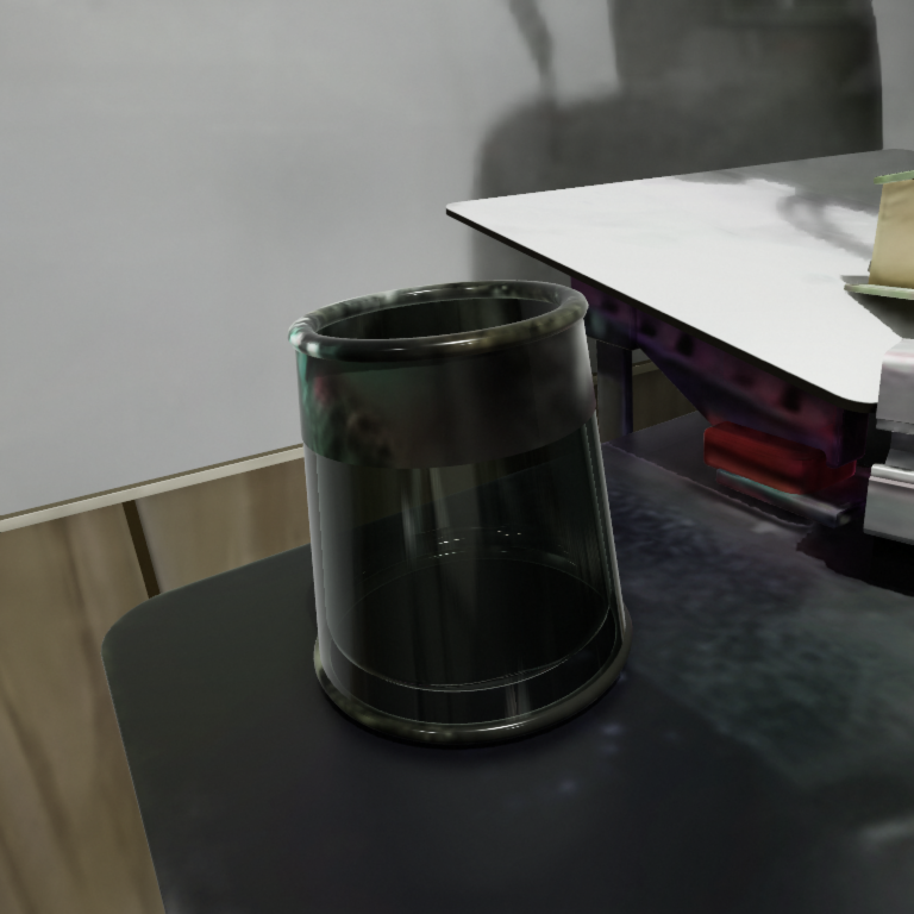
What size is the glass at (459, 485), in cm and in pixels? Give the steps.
Real size ≈ 9.0 cm
Endpoints: (443, 283), (481, 743)
Size in the image = √((481 - 443)² + (743 - 283)²) = 462 px
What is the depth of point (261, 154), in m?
0.44
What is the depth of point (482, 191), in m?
0.50
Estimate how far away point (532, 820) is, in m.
0.12
